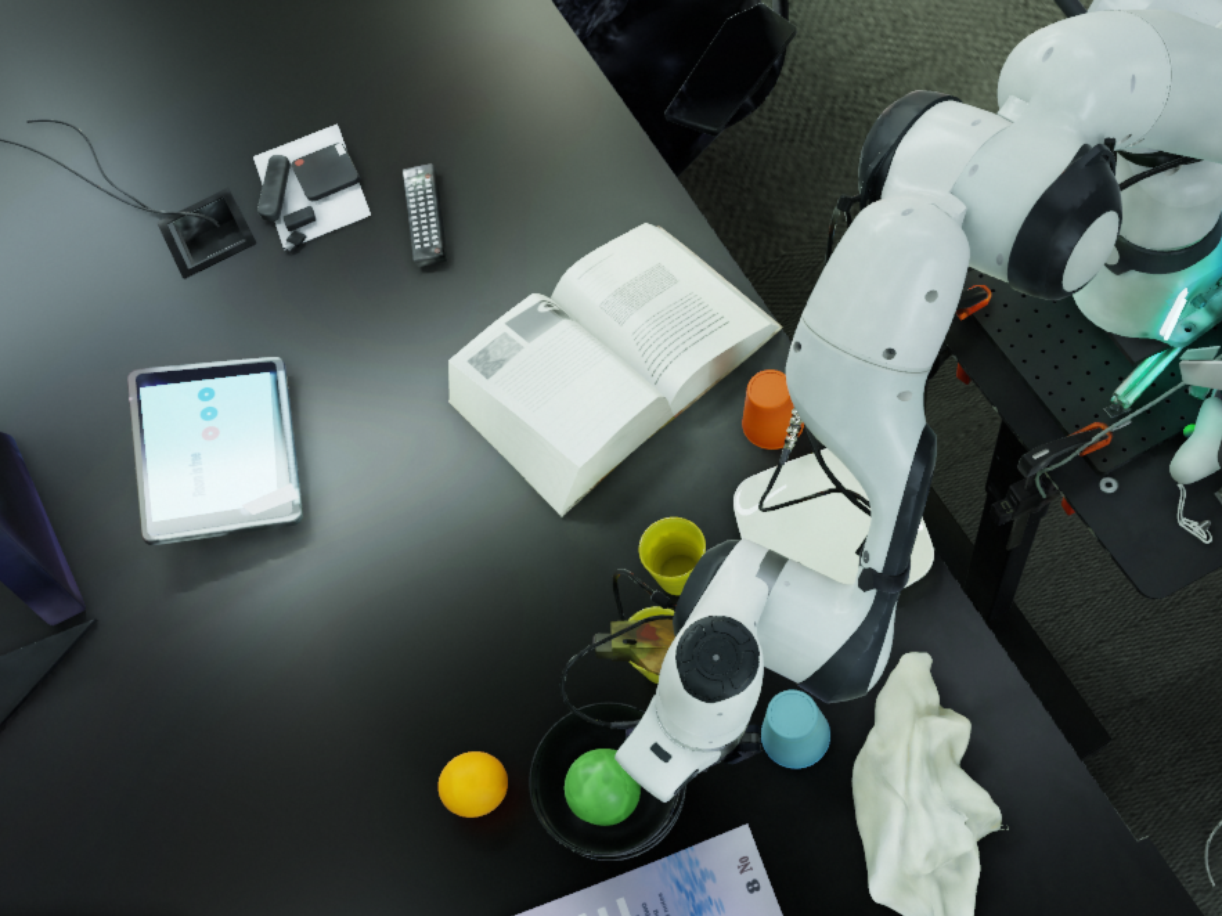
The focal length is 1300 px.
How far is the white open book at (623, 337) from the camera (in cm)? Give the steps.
Real size: about 37.3 cm
Edges: (494, 448), (708, 265)
Size in the image = sqrt((708 - 494)^2 + (448 - 265)^2) = 282 px
Depth = focal length * real size / size in the image = 1300 * 37.3 / 282 = 172.0 cm
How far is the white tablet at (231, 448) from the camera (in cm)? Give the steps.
Real size: about 20.5 cm
Edges: (134, 458), (294, 443)
Size in the image = sqrt((294 - 134)^2 + (458 - 443)^2) = 161 px
Depth = focal length * real size / size in the image = 1300 * 20.5 / 161 = 165.5 cm
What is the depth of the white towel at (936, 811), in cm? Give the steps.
Real size: about 14.4 cm
Edges: (858, 826), (992, 801)
Size in the image = sqrt((992 - 858)^2 + (826 - 801)^2) = 136 px
Depth = focal length * real size / size in the image = 1300 * 14.4 / 136 = 137.6 cm
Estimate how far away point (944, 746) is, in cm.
139.9
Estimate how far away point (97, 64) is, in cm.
209.9
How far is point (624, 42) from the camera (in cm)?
231.7
